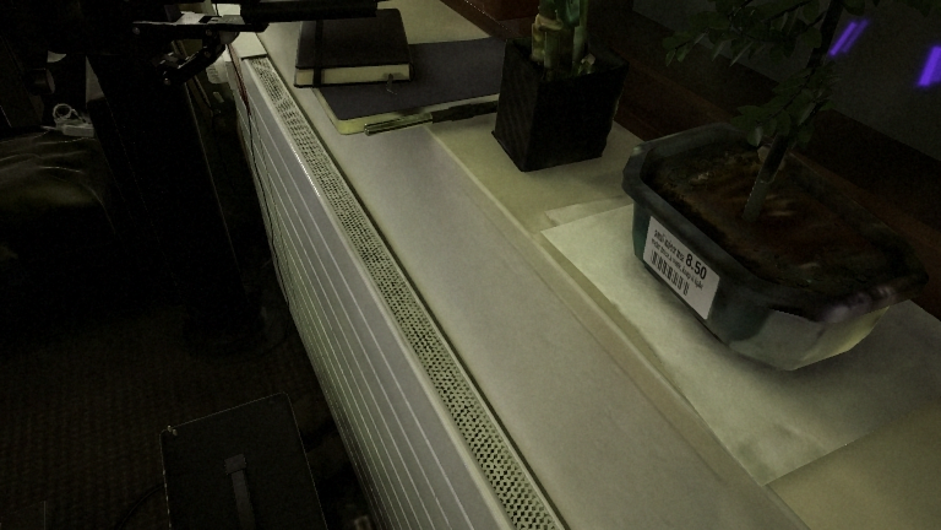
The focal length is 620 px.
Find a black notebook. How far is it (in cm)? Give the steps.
Position in the image: (319, 65)
Opposite edges: (297, 46), (410, 50)
Span in the image = sqrt((410 - 297)^2 + (50 - 46)^2) = 113 px
Actual span ≈ 9.4 cm
Depth = focal length * actual span / span in the image = 620 * 9.4 / 113 = 51.6 cm
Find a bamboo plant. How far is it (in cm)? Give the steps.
Position in the image: (572, 119)
Opposite edges: (501, 78), (621, 96)
Span in the image = sqrt((621 - 501)^2 + (96 - 78)^2) = 121 px
Actual span ≈ 8.4 cm
Depth = focal length * actual span / span in the image = 620 * 8.4 / 121 = 43.0 cm
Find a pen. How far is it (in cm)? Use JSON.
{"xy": [449, 115], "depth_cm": 46.6}
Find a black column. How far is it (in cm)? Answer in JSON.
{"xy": [146, 117], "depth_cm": 133.0}
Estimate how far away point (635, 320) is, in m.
0.311
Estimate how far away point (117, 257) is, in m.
1.750
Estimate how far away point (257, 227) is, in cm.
218.8
